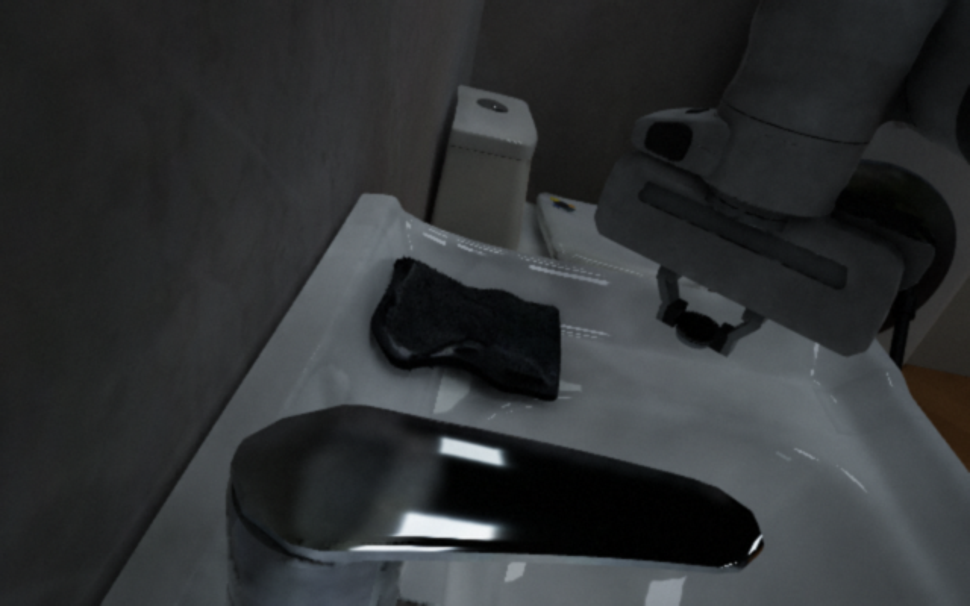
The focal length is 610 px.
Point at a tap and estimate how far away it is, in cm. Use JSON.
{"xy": [452, 490], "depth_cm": 12.9}
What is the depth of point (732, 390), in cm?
50.3
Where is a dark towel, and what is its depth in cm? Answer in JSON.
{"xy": [429, 308], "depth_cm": 43.5}
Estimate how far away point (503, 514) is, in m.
0.13
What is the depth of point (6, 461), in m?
0.16
